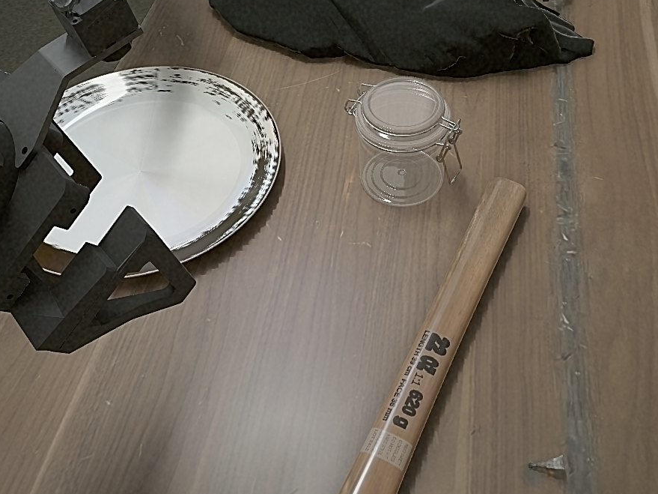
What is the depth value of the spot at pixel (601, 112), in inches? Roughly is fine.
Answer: About 28 inches.
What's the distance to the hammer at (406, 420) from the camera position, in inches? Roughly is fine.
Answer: About 20 inches.
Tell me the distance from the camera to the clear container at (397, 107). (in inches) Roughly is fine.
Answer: About 24 inches.
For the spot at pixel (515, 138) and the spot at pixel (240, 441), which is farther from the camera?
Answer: The spot at pixel (515, 138).
